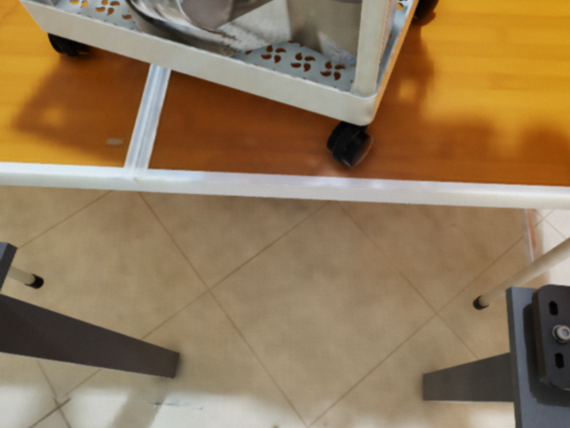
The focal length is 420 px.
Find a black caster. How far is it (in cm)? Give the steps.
Location: (349, 149)
Edges: (330, 134), (369, 149)
Size in pixels = sqrt((369 - 330)**2 + (149 - 134)**2) = 42 px
Real size ~ 3.7 cm
Distance = focal length * real size / size in pixels = 420 * 3.7 / 42 = 37.0 cm
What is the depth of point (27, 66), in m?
0.426
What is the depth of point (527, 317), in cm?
32.5
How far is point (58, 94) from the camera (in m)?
0.413
